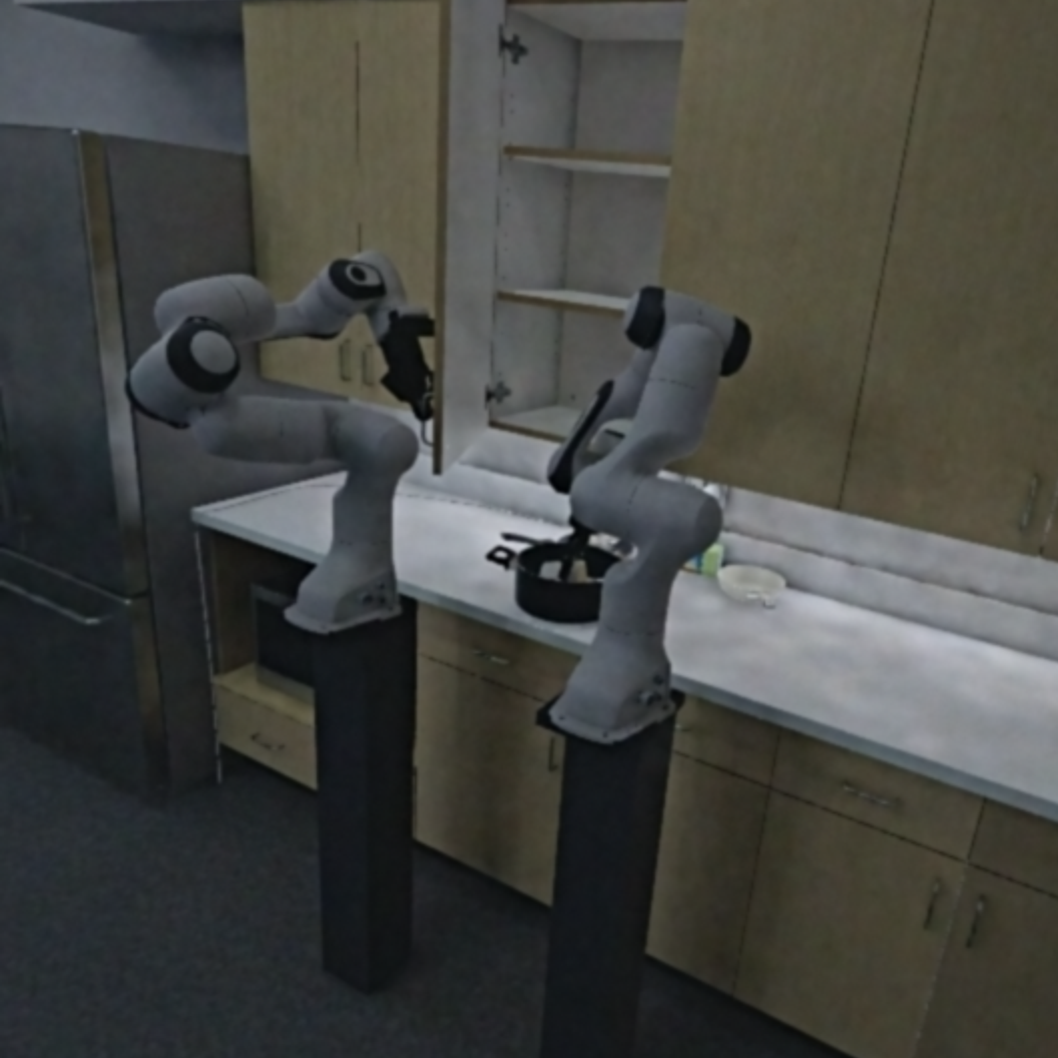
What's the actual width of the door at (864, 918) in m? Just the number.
0.37
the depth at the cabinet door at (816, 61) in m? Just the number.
1.51
